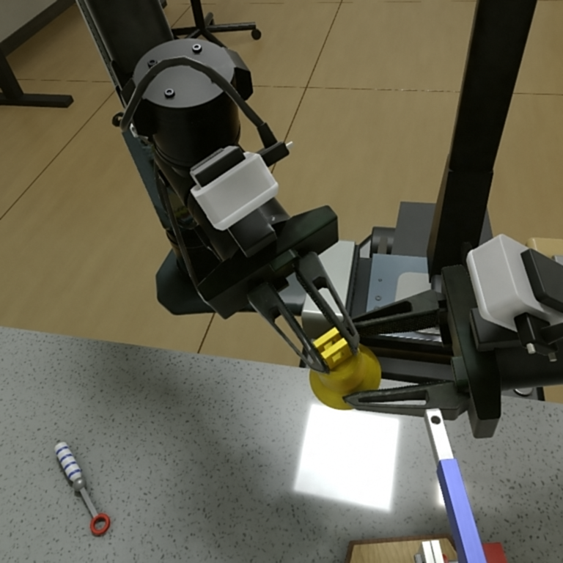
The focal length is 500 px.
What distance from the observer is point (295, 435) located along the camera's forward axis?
1.684 ft

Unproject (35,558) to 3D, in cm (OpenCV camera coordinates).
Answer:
(-22.7, 25.6, 45.8)

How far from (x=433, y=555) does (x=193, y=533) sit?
0.816ft

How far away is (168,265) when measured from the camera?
70.6 centimetres

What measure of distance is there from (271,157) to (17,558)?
1.460 ft

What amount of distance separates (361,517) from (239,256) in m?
0.283

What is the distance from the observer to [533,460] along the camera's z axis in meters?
0.475

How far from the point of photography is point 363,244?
1.367 metres

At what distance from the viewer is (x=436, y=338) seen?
60.7 centimetres

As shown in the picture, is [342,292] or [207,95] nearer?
[207,95]

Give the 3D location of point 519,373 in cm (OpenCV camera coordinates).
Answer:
(14.5, 5.6, 30.3)

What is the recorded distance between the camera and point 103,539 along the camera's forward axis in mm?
464

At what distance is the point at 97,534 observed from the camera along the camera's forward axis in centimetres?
46.3

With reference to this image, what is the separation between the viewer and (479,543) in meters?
0.211

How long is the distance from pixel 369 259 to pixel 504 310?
0.473 meters

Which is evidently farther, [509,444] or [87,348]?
[87,348]

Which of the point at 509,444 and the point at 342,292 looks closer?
the point at 509,444
